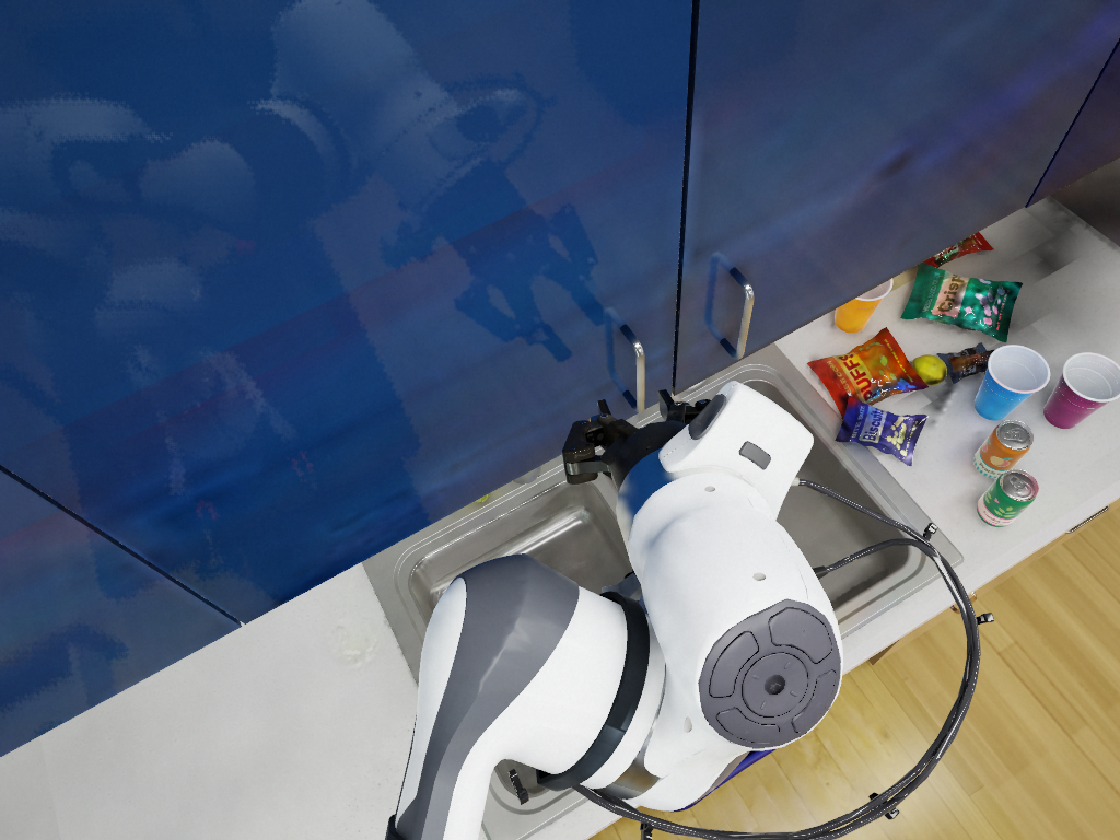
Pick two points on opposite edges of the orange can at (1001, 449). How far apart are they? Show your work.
Real size ≈ 10.6 cm
Edges: (982, 473), (1024, 424)
Size in pixels = √((1024 − 982)² + (473 − 424)²) = 65 px
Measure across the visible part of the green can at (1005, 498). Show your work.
Real size ≈ 10.7 cm
Edges: (983, 521), (1030, 474)
Size in pixels = √((1030 − 983)² + (521 − 474)²) = 66 px
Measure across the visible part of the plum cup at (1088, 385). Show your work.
Real size ≈ 13.2 cm
Edges: (1069, 428), (1103, 355)
Size in pixels = √((1103 − 1069)² + (428 − 355)²) = 81 px
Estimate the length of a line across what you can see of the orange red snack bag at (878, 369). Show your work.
Real size ≈ 14.5 cm
Edges: (829, 392), (906, 357)
Size in pixels = √((906 − 829)² + (392 − 357)²) = 85 px
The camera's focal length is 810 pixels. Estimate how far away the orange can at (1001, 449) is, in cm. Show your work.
Depth = focal length × real size ÷ size in pixels = 810 × 10.6 ÷ 65 = 132.1 cm
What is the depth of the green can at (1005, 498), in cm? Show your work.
Depth = focal length × real size ÷ size in pixels = 810 × 10.7 ÷ 66 = 131.3 cm
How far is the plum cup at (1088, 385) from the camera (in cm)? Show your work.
Depth = focal length × real size ÷ size in pixels = 810 × 13.2 ÷ 81 = 132.0 cm
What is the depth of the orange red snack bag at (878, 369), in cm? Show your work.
Depth = focal length × real size ÷ size in pixels = 810 × 14.5 ÷ 85 = 138.2 cm
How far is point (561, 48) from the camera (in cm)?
42.8
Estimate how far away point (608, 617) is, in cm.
42.6
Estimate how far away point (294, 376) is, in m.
0.516
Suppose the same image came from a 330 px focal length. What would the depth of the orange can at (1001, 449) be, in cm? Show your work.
Depth = focal length × real size ÷ size in pixels = 330 × 10.6 ÷ 65 = 53.8 cm
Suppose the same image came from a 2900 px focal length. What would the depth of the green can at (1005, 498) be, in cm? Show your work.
Depth = focal length × real size ÷ size in pixels = 2900 × 10.7 ÷ 66 = 470.2 cm
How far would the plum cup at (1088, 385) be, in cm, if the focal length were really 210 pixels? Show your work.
Depth = focal length × real size ÷ size in pixels = 210 × 13.2 ÷ 81 = 34.2 cm
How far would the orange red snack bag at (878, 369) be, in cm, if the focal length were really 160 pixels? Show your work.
Depth = focal length × real size ÷ size in pixels = 160 × 14.5 ÷ 85 = 27.3 cm
